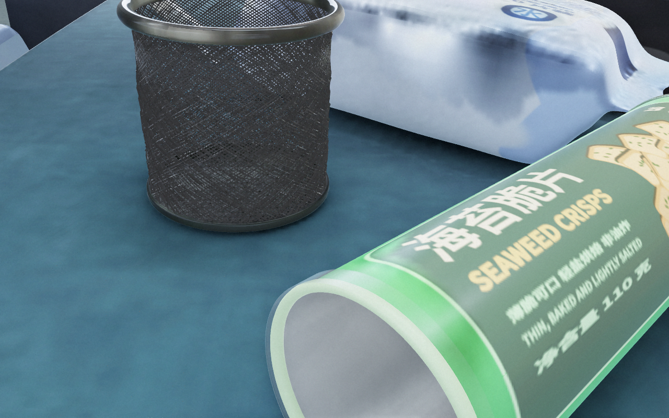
- Not the pixel distance, the real one: how far is the black cup at 230,202 from the surface at 387,26?
[A] 8.5 inches
[B] 5.5 inches
[C] 13.1 inches
[D] 3.5 inches
- [B]
- By how much does the camera's distance to the surface at 500,132 exceed its distance to the black cup at 230,202?
[A] 3.9 inches
[B] 1.4 inches
[C] 2.3 inches
- [C]
- Determine whether the surface at 515,167 is located at a distance greater than 10 inches from the camera.
[A] Yes
[B] No
- [A]
- what depth is the surface at 387,26 at
[A] 13.0 inches
[B] 118.4 inches
[C] 27.2 inches
[D] 56.7 inches
- [A]
